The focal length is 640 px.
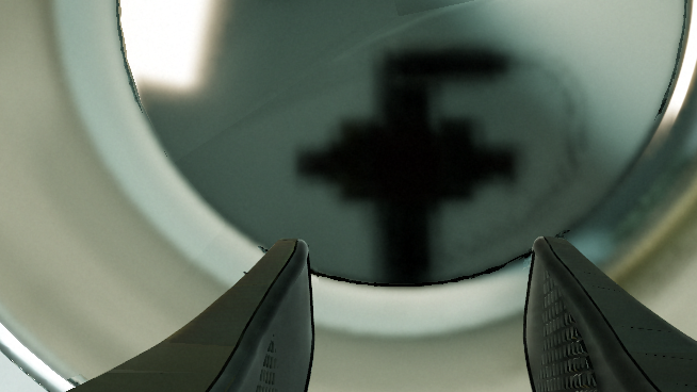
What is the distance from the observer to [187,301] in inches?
8.70

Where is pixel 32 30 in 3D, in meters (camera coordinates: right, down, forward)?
(-0.100, -0.053, 0.211)

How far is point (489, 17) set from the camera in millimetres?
217

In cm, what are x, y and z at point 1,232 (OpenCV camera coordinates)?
(-9.9, 1.1, 18.9)

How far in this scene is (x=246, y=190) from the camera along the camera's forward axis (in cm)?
23.5

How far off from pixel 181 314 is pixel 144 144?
63 mm

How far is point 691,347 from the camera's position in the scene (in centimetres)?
7.5

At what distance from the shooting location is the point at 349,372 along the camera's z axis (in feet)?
0.72

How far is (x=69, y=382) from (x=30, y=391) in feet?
0.34

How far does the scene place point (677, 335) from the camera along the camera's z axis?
7.8cm

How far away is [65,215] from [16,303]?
0.04m

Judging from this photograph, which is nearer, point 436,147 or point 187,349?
point 187,349

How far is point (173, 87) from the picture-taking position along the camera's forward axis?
230 mm

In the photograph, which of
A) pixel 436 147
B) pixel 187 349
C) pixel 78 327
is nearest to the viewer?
pixel 187 349

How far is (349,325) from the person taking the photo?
232mm

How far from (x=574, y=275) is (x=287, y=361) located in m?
0.05

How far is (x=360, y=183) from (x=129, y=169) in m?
0.08

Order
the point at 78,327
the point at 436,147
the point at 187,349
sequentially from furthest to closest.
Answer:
1. the point at 436,147
2. the point at 78,327
3. the point at 187,349

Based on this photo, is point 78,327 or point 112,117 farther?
point 112,117

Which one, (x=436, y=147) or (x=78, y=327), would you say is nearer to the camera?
(x=78, y=327)

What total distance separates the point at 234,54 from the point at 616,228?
0.483 ft

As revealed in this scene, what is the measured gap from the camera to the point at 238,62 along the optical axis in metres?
0.23

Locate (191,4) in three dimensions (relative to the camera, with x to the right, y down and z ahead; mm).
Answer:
(-53, -65, 224)
